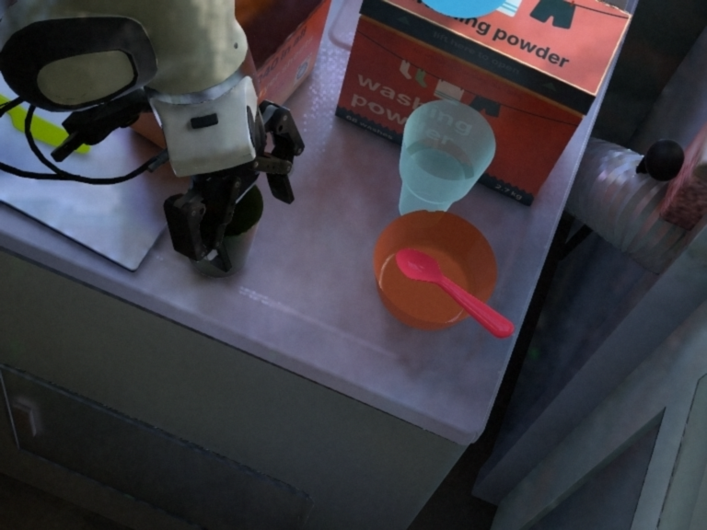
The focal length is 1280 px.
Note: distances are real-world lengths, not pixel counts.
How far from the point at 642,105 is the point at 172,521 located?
3.183 ft

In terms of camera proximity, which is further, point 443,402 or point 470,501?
point 470,501

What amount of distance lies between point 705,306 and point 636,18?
649mm

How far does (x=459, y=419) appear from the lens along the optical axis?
1200 mm

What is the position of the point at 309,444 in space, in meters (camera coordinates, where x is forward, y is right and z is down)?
(1.377, -0.047, 0.193)

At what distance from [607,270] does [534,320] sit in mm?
509

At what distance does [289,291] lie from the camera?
123.3 centimetres

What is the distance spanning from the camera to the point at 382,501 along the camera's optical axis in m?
1.442

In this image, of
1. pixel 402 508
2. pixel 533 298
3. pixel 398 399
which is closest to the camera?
pixel 398 399

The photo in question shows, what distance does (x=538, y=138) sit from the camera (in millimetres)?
1209

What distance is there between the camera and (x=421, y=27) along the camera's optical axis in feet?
3.746

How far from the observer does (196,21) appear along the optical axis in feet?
3.028

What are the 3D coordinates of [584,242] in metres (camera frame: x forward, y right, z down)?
(2.136, 0.384, -0.038)

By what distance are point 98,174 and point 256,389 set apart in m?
0.267

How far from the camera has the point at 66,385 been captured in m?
1.516

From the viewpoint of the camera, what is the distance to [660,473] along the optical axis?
1.272m

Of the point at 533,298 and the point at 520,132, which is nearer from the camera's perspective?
the point at 520,132
